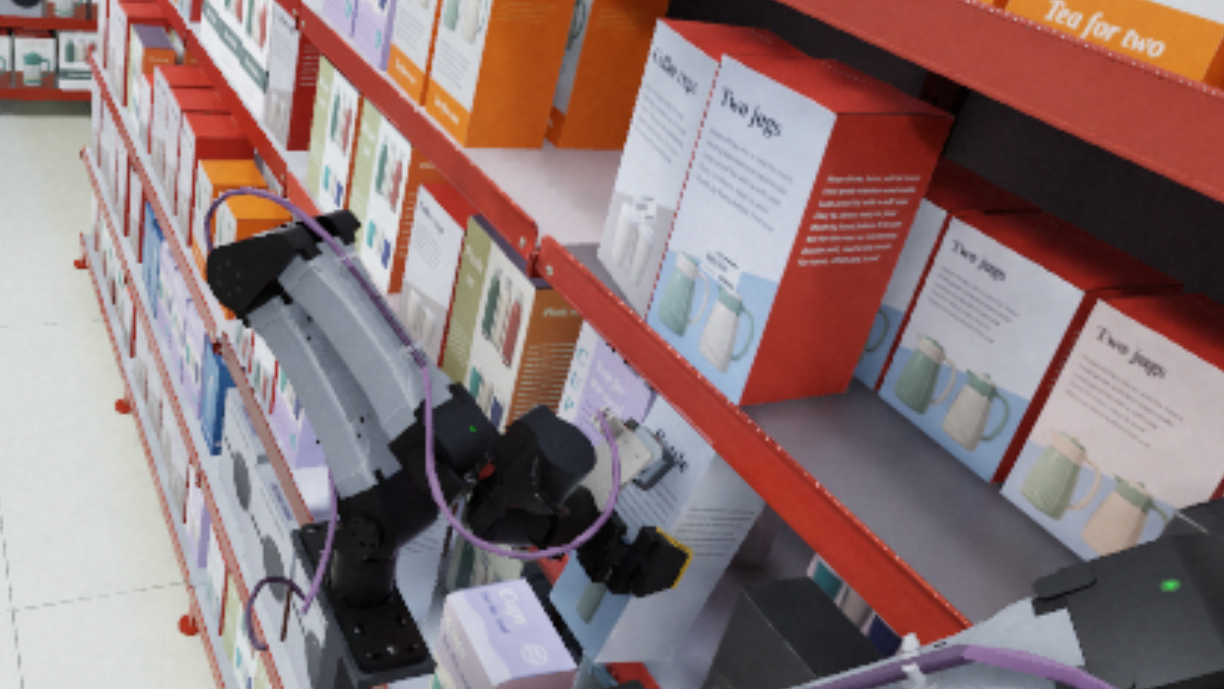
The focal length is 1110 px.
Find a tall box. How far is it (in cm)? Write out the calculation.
Position in the image: (663, 84)
Edges: (598, 256), (742, 27)
Size in the image = sqrt((742 - 598)^2 + (256 - 27)^2) = 271 px
True size: about 27.6 cm
Distance from the camera = focal length * true size / size in the image = 1110 * 27.6 / 271 = 113.0 cm
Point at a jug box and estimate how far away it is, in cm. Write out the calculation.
Position in the image: (758, 311)
Edges: (683, 192), (892, 275)
Size in the image = sqrt((892 - 683)^2 + (275 - 192)^2) = 225 px
True size: about 19.3 cm
Distance from the camera = focal length * true size / size in the image = 1110 * 19.3 / 225 = 95.2 cm
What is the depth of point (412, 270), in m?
1.58
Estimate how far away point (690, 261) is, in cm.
100.9
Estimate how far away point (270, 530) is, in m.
1.92
